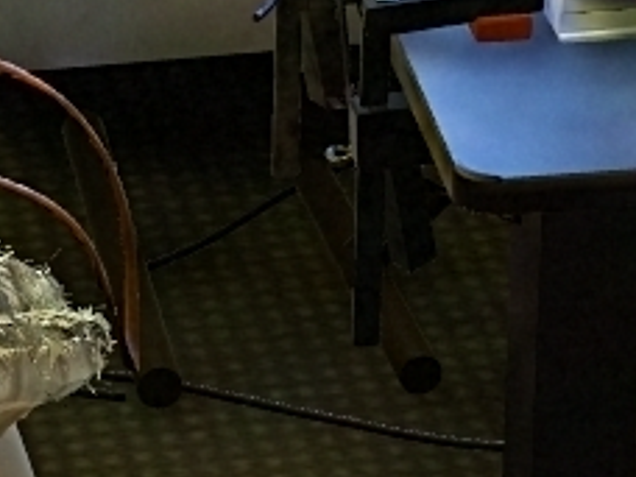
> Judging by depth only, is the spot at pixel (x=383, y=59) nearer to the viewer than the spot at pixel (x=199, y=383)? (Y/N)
Y
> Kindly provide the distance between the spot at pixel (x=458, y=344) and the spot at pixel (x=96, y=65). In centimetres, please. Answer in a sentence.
The actual distance between the spot at pixel (x=458, y=344) and the spot at pixel (x=96, y=65) is close to 62cm.
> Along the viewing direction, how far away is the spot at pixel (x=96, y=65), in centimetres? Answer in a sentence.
Judging by eye, the spot at pixel (x=96, y=65) is 472cm from the camera.
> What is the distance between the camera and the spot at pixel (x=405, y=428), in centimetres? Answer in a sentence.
The spot at pixel (x=405, y=428) has a depth from the camera of 412cm.
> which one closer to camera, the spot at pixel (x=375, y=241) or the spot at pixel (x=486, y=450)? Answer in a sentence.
Of the two, the spot at pixel (x=375, y=241) and the spot at pixel (x=486, y=450), the one nearest the camera is the spot at pixel (x=375, y=241).
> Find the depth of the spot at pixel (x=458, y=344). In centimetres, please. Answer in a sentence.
Measured from the camera, the spot at pixel (x=458, y=344) is 425cm away.
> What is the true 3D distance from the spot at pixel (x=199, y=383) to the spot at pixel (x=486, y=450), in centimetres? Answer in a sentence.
From the spot at pixel (x=199, y=383) to the spot at pixel (x=486, y=450) it is 26cm.
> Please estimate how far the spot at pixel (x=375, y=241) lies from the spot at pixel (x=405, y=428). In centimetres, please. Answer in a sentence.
In the real scene, the spot at pixel (x=375, y=241) and the spot at pixel (x=405, y=428) are separated by 101cm, point to point.
